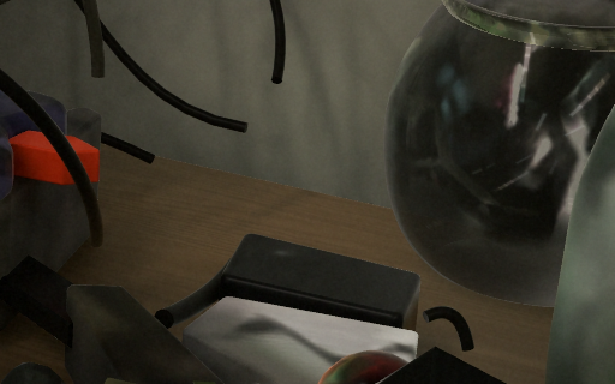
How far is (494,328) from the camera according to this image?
69.7 cm

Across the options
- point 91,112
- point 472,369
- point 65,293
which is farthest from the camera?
point 91,112

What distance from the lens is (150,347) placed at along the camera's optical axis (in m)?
0.560

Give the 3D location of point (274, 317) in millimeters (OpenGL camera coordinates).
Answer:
(-13, -48, -613)

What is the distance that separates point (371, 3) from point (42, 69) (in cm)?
23.6

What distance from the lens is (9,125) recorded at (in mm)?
658

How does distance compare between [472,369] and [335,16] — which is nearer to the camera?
[472,369]

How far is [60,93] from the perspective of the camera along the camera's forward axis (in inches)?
39.32

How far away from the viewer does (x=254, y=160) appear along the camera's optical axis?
94.2cm

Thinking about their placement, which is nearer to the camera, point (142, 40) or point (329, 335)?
point (329, 335)

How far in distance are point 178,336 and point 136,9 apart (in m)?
0.344

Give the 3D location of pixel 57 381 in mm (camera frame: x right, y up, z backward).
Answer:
(-75, -57, -478)

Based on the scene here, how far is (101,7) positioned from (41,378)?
20.61 inches

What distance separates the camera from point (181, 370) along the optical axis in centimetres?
54.3

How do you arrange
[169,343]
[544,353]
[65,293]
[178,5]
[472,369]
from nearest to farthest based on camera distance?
[472,369] → [169,343] → [65,293] → [544,353] → [178,5]

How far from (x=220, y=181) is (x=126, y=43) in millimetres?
139

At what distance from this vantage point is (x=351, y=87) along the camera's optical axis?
2.952 ft

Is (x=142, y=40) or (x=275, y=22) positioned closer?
(x=275, y=22)

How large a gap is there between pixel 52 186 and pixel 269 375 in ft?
0.587

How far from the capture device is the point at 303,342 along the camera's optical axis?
23.20 inches

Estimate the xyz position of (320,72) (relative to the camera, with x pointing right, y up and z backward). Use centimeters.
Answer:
(0.7, 6.8, -90.7)

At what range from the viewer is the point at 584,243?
1.794 ft

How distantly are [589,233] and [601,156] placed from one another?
1.05 inches
